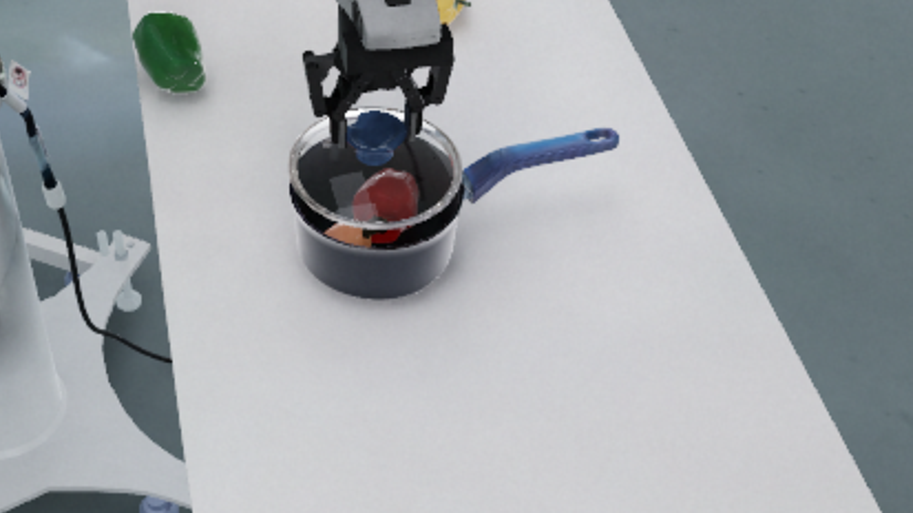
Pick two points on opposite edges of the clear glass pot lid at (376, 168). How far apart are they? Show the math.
Physical size ≈ 17.0 cm
Edge pixels: (287, 168), (461, 168)
Apparent size = 461 - 287 = 174 px
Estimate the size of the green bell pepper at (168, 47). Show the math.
Physical size ≈ 9.4 cm
Edge pixels: (158, 11), (181, 92)
Apparent size = sqrt((181 - 158)^2 + (92 - 11)^2) = 84 px
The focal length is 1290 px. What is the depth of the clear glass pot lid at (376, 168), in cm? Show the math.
Depth = focal length * physical size / apparent size = 1290 * 17.0 / 174 = 126.0 cm
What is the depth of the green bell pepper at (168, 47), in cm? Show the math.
Depth = focal length * physical size / apparent size = 1290 * 9.4 / 84 = 144.4 cm
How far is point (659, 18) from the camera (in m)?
2.872
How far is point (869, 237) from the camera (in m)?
2.442
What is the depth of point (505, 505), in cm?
113.8
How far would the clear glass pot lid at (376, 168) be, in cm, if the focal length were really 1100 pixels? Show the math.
Depth = focal length * physical size / apparent size = 1100 * 17.0 / 174 = 107.5 cm
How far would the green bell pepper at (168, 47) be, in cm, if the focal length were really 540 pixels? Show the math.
Depth = focal length * physical size / apparent size = 540 * 9.4 / 84 = 60.4 cm
